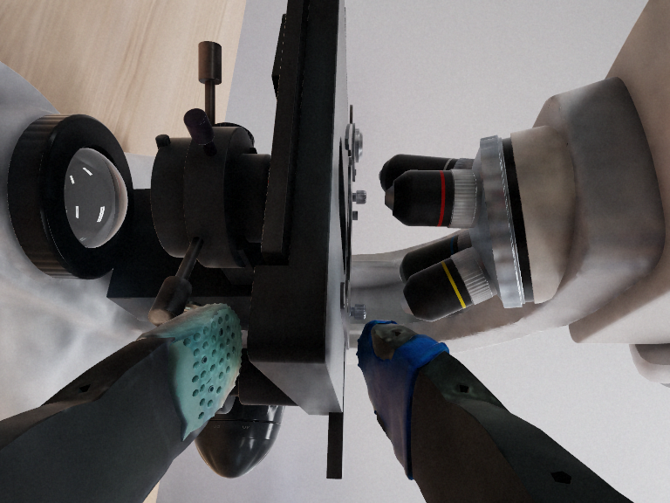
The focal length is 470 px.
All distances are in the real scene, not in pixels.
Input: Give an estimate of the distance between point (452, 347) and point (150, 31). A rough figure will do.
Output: 0.38 m.
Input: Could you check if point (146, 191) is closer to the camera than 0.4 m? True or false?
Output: True.
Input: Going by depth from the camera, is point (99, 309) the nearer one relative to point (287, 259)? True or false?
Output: False.
